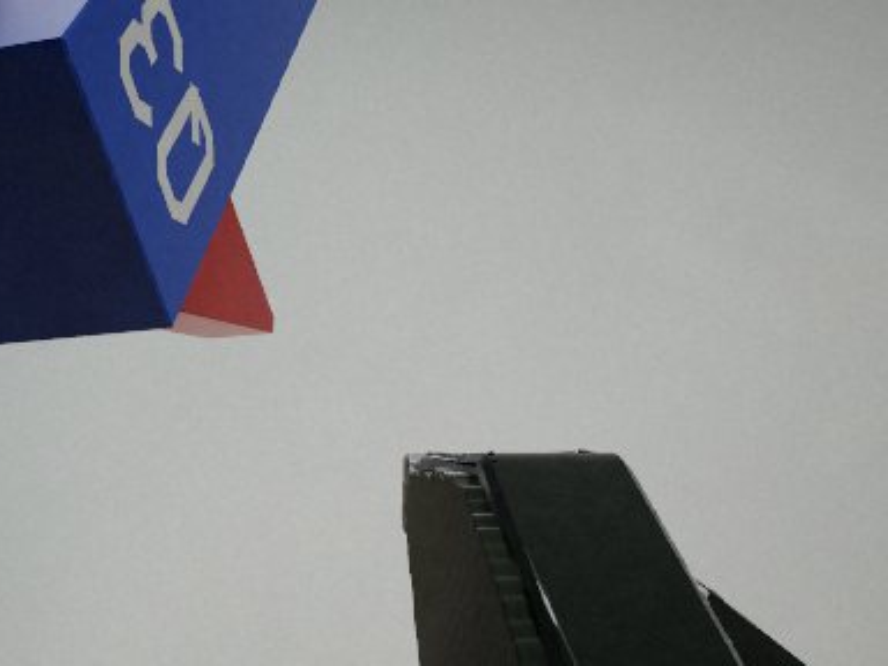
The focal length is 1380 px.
lateral correction for the spot at (12, 142):
Left: 1 cm.
the spot at (12, 142) forward offset from the jaw tips along the tool axis:
3 cm.
measured fingertip distance to the spot at (98, 225):
3 cm.
up/down move to align with the spot at (12, 142) (tool frame):
Up: 2 cm.
